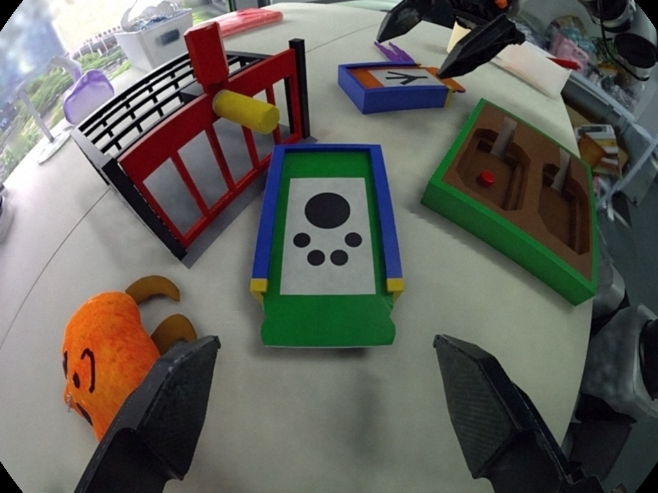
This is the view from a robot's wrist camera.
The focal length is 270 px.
- lens-to-surface at <347, 117> distance (m): 0.225
- lens-to-orange plush toy near <95, 369> distance (m): 0.077
- the jail near <229, 163> to the yellow cylinder near <251, 112> dist (m): 0.093
- the brown tray near <534, 224> distance from the surface at <44, 329> (m): 0.368
- line length the surface at <527, 457> to the orange plush toy near <95, 369> (m): 0.152
